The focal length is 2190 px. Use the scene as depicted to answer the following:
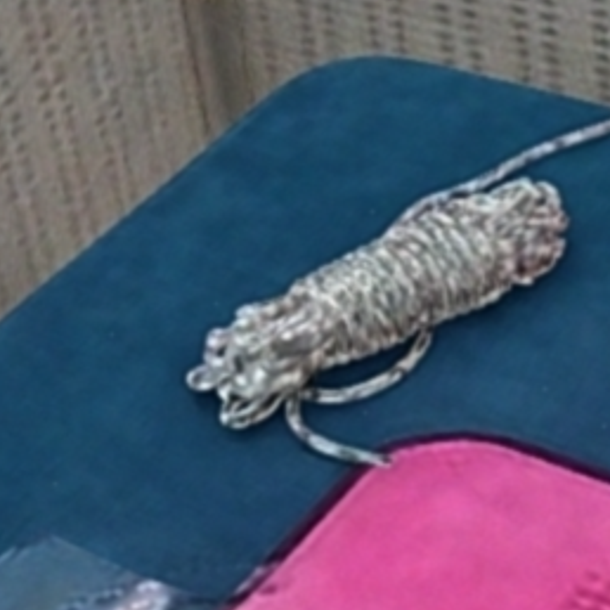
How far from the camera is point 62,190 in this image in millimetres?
1523

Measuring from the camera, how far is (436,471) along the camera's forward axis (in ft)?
2.65

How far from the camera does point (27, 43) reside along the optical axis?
1.45 meters

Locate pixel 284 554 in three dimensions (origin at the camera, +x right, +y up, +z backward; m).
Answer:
(-0.007, -0.088, -0.781)

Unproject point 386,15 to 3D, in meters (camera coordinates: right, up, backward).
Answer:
(0.060, 0.212, -1.599)

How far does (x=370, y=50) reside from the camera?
163.0 cm

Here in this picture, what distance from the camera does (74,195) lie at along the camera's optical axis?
1540 millimetres

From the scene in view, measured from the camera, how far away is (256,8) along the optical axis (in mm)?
1672

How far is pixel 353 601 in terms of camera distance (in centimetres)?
75.9

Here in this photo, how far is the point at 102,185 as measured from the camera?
1578 millimetres

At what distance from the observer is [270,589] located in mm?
769

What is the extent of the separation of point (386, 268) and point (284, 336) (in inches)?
2.17

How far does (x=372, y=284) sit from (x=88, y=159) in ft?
2.41

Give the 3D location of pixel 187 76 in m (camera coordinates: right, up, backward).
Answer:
(-0.090, 0.176, -1.684)
